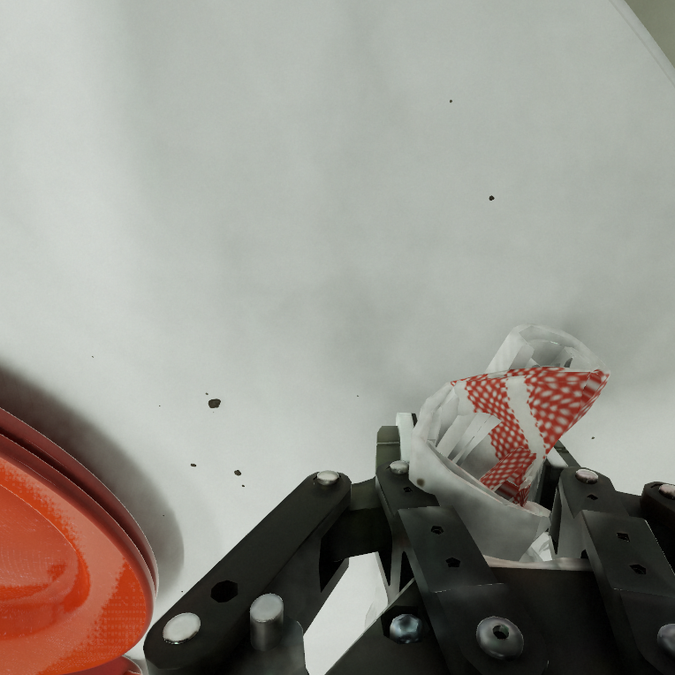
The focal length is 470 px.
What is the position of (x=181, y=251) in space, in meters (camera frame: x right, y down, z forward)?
(-0.050, -0.027, 0.159)

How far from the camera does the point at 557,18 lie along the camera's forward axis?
0.382ft

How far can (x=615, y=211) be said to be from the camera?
138 mm

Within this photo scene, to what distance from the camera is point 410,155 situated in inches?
5.36

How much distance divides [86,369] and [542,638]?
7.20 inches

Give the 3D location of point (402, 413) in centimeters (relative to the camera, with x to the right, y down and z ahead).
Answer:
(2.3, 2.7, 15.6)

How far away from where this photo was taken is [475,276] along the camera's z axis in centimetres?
15.4

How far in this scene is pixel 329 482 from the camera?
0.110 metres

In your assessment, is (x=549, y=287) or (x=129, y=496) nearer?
(x=549, y=287)

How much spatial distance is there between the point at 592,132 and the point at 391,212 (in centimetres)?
5.9

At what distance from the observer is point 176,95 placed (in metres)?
0.134

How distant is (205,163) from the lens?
143mm

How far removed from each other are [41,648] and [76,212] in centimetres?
26.8

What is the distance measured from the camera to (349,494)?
0.110 m

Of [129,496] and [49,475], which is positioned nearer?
[49,475]

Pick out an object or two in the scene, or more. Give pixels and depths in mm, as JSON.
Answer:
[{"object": "tea towel", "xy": [551, 388], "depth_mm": 98}]

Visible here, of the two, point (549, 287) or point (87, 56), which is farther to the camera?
point (549, 287)

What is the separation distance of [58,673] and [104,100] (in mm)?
320
